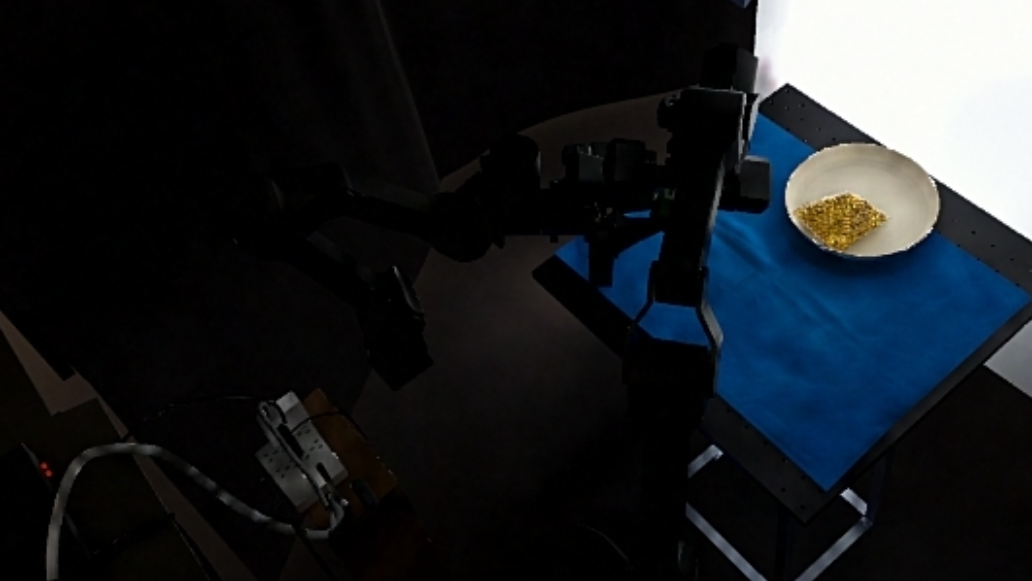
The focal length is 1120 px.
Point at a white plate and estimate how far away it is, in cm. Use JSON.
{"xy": [819, 177], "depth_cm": 156.1}
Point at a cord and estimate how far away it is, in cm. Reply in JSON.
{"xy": [115, 449], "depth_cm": 141.3}
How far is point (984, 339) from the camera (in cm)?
137.2
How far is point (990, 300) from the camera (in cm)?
140.5
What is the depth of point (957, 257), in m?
1.452
